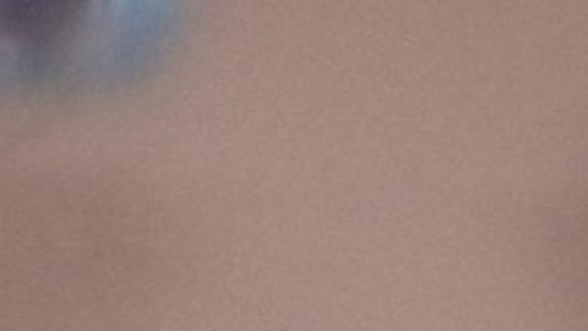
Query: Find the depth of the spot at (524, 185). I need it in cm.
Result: 69.3 cm
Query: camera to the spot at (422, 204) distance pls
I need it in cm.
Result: 68.1 cm
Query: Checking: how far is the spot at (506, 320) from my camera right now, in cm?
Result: 65.7 cm
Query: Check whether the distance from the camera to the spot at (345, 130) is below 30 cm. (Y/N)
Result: N
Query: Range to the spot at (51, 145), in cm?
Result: 67.0 cm
